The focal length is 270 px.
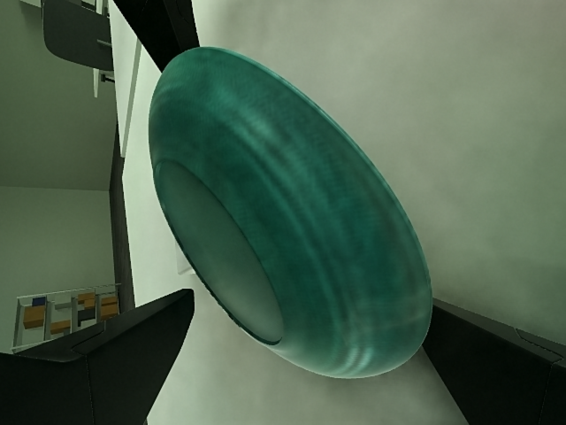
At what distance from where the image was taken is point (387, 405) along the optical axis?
12.4 centimetres

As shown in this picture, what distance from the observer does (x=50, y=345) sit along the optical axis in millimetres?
58

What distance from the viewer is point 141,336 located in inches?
2.82

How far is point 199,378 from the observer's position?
0.317 metres

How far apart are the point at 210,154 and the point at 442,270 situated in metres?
0.098

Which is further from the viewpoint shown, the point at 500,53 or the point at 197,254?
the point at 197,254

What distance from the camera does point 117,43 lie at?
3.145 ft

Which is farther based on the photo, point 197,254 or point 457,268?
point 197,254

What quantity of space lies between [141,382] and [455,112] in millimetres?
137

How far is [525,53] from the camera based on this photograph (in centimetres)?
8.6

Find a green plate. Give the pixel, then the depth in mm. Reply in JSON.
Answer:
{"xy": [366, 302], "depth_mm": 81}

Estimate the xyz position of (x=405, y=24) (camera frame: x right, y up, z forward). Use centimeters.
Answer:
(5.4, 8.3, 11.8)

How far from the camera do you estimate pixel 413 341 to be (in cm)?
8.6

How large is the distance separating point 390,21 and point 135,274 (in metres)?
0.736

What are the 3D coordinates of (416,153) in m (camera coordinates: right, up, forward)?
(0.057, 0.025, 0.114)

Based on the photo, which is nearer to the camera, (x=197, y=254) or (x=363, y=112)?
(x=363, y=112)

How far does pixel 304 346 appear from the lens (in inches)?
4.22

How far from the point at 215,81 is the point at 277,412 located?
215 millimetres
